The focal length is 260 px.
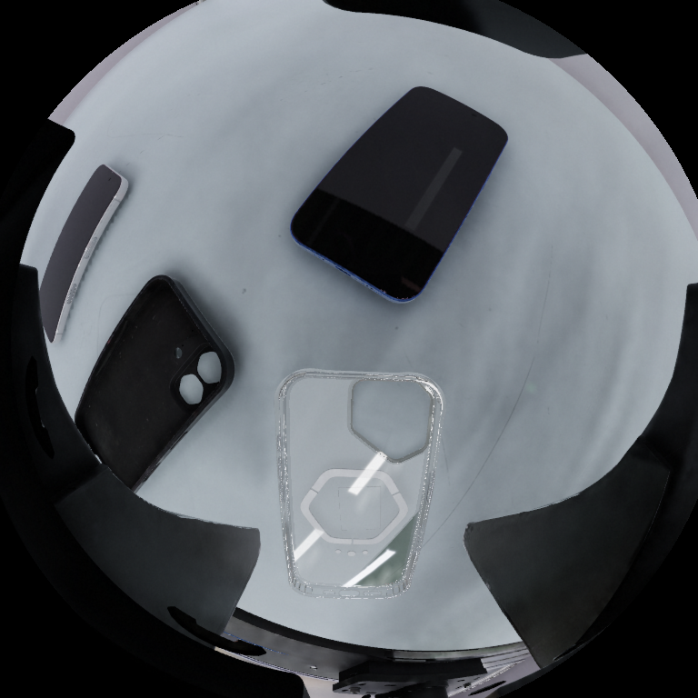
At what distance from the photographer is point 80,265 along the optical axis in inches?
4.38

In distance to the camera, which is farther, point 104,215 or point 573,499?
point 104,215

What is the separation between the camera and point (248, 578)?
67 mm

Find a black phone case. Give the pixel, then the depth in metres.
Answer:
(153, 410), 0.118 metres

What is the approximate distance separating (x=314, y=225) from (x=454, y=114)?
11.9 centimetres

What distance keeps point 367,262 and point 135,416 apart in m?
0.160

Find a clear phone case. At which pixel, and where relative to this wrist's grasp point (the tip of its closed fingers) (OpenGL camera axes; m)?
(337,542), offset (-0.013, -0.038, -0.036)

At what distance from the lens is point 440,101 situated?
0.105 metres

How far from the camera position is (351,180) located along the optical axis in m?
0.110

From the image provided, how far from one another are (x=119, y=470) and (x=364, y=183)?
24.0 cm

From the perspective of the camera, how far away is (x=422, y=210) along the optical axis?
110mm

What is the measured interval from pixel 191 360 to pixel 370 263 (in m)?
0.103

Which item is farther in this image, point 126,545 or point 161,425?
point 161,425

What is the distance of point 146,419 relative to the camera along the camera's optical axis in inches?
4.67

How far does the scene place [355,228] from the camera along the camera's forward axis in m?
0.111

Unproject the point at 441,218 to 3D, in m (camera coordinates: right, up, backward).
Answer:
(0.044, 0.062, -0.109)

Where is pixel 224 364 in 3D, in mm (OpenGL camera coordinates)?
(-56, -7, -108)

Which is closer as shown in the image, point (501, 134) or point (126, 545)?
point (126, 545)

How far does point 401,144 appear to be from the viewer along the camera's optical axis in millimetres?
108
